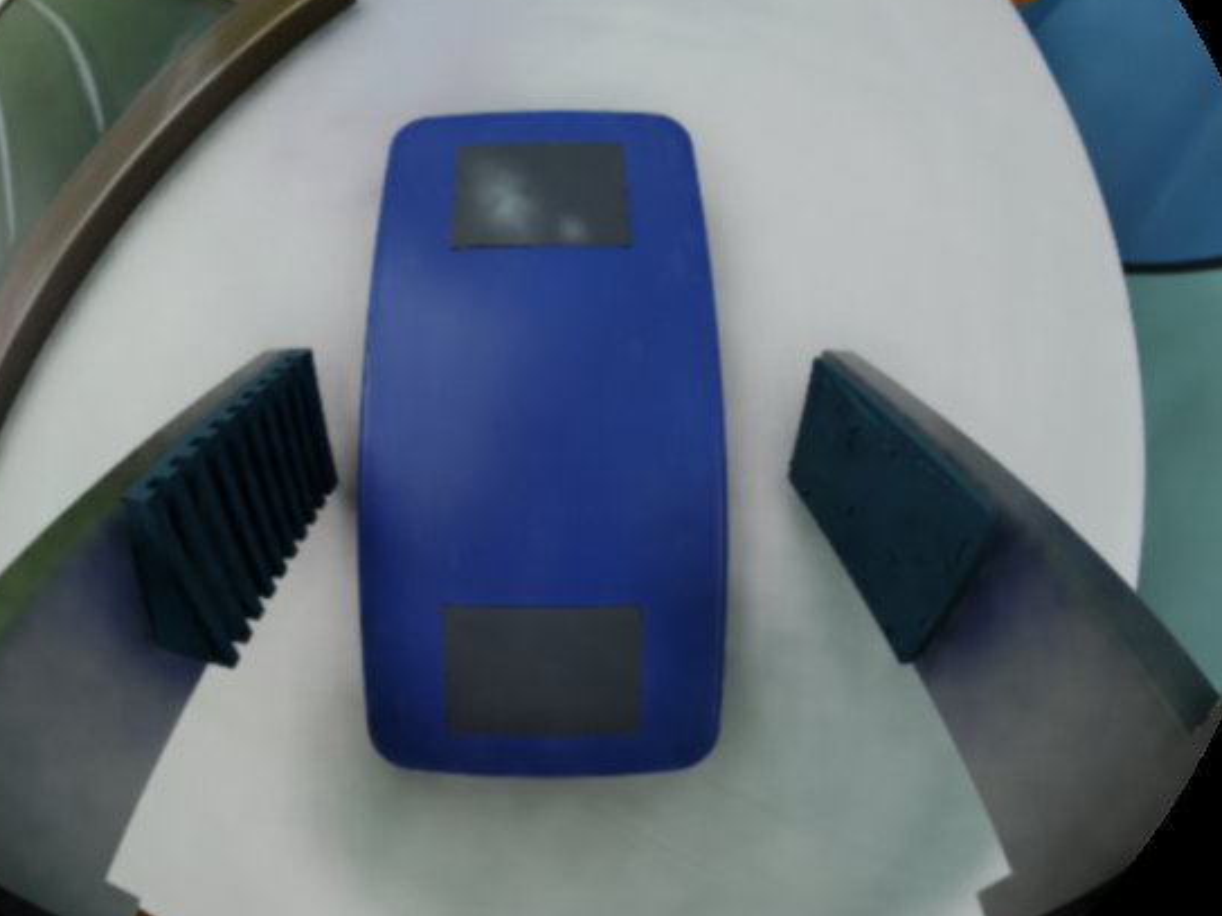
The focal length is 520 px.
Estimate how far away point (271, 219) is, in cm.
10.5
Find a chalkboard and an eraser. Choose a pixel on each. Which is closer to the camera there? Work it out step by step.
Chalkboard: at (50, 109), depth: about 11.0 cm
Eraser: at (484, 647), depth: about 6.6 cm
Comparison: 6.6 < 11.0
Answer: eraser
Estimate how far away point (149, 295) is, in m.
0.103
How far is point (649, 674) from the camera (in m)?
0.065
